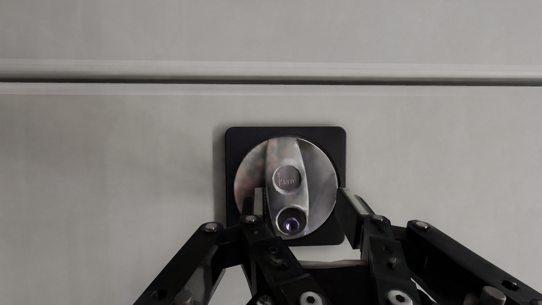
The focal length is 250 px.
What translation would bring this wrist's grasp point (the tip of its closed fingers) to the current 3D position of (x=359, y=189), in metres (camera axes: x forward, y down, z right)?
(0.014, -0.004, 0.046)

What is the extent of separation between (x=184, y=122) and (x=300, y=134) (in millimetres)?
81

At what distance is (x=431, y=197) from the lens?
0.189 metres

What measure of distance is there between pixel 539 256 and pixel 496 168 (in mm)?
81

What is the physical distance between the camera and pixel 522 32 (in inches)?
7.27

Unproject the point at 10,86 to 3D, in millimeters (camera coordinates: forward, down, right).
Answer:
(165, -44, -174)

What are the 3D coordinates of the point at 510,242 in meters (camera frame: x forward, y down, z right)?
(0.195, 0.071, 0.188)

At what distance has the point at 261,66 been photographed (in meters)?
0.174

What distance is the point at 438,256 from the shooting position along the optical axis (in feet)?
0.337

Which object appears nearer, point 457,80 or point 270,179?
point 270,179

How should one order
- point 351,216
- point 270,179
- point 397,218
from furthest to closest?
1. point 397,218
2. point 270,179
3. point 351,216

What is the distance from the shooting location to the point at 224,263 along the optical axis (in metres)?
0.115

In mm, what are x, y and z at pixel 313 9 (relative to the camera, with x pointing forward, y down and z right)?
(175, -100, 30)

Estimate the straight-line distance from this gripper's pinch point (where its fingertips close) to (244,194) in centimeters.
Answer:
3.8

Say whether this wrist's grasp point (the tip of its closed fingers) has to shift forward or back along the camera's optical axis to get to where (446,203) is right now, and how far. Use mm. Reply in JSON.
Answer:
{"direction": "forward", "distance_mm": 19}

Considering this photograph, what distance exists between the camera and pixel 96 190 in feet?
0.568

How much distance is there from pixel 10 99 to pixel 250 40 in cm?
16.5

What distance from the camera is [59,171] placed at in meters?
0.171

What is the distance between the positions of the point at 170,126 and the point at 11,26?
0.119 meters

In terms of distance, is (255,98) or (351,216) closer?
(351,216)

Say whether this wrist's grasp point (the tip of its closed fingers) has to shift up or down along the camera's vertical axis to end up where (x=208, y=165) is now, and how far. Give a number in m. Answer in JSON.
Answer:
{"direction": "up", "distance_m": 0.022}

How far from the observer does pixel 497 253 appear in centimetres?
19.5

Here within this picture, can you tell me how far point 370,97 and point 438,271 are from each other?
119 mm

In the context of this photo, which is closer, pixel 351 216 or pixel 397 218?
pixel 351 216

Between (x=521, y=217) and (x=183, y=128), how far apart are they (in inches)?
10.52

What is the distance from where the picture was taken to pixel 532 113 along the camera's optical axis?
0.190m

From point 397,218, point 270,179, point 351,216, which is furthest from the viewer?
point 397,218
